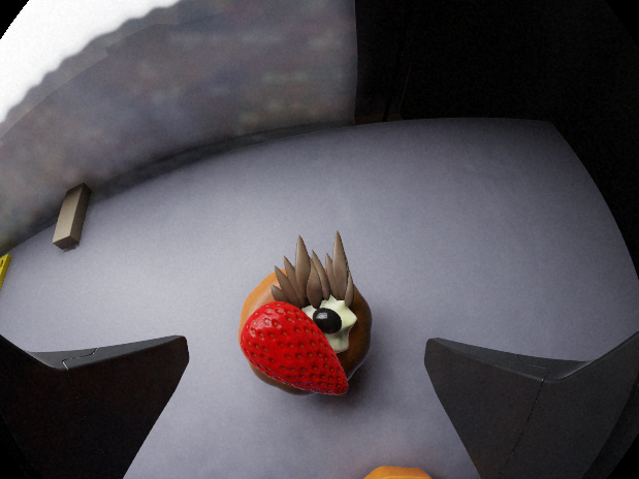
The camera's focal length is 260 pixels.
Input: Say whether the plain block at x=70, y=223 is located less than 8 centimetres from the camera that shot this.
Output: no
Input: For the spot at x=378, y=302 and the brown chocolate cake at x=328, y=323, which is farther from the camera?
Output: spot at x=378, y=302
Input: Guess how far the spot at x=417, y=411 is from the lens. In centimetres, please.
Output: 11.2
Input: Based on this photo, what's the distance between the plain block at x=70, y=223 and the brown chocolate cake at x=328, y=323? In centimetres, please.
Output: 22.6
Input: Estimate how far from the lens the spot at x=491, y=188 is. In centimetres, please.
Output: 18.2
